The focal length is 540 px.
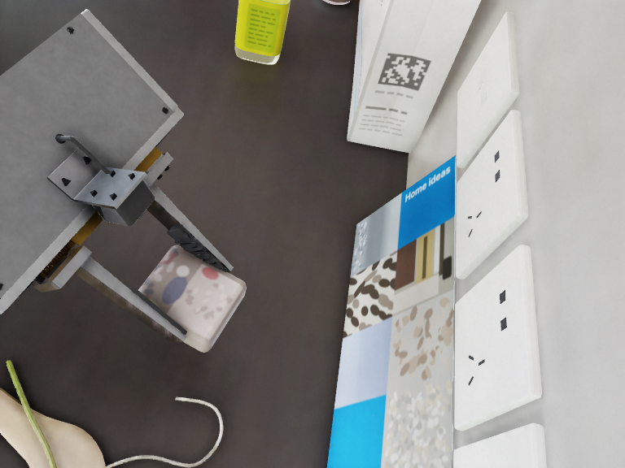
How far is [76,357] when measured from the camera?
0.43m

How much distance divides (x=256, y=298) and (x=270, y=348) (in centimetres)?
4.7

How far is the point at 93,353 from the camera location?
437 millimetres

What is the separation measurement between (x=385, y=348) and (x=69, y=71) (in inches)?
11.43

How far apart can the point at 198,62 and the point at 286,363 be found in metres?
0.36

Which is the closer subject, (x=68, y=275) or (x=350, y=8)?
(x=68, y=275)

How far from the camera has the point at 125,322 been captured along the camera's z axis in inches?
17.90

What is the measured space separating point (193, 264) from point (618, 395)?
0.866 feet

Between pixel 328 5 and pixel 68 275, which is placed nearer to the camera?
pixel 68 275

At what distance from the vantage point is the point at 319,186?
56.5cm

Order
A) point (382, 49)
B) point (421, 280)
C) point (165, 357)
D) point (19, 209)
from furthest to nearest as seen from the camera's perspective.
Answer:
point (382, 49)
point (165, 357)
point (421, 280)
point (19, 209)

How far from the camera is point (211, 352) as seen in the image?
0.46 m

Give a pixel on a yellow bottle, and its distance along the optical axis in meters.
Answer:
[266,28], 0.589 meters

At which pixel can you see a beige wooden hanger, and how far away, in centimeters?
(84, 448), 39.6 centimeters

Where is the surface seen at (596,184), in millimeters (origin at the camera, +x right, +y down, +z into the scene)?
(130, -23, 250)

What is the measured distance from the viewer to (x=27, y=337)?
43.4cm

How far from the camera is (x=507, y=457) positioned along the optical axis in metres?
0.26

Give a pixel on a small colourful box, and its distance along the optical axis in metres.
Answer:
[209,291], 0.368 metres

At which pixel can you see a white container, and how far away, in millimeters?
(395, 77), 521 millimeters

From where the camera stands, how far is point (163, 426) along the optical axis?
421 mm

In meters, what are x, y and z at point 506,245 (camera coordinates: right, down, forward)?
(0.115, 0.007, 0.324)
